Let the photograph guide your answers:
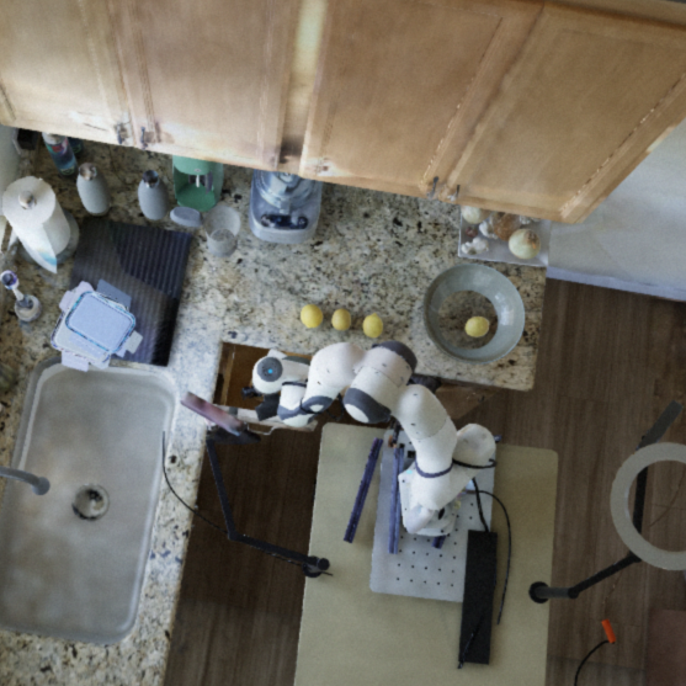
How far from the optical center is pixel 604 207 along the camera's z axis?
3.55 metres

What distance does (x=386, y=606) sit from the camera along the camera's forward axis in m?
3.11

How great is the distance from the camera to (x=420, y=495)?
9.135 ft

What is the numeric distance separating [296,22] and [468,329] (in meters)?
1.37

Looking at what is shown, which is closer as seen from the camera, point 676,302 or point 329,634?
point 329,634

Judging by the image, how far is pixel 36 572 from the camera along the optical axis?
3204 mm

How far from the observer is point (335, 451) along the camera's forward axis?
3.19m

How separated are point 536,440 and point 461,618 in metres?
1.16

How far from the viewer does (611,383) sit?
4.21m

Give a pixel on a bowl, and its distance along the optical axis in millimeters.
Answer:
(461,283), 3231 millimeters

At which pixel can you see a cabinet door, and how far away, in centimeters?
(557,164), 247.8 centimeters

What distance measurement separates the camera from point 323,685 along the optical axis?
3047mm

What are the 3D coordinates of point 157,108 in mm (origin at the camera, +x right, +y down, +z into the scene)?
(-420, -529, 2491)

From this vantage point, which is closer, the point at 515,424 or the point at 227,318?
the point at 227,318

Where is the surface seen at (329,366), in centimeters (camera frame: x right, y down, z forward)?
(-3.3, 5.7, 270.5)

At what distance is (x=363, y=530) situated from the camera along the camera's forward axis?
314.9 centimetres

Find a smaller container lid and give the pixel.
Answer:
(100,315)

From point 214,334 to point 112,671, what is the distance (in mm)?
953

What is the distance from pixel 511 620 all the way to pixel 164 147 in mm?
1608

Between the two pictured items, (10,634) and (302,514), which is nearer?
(10,634)
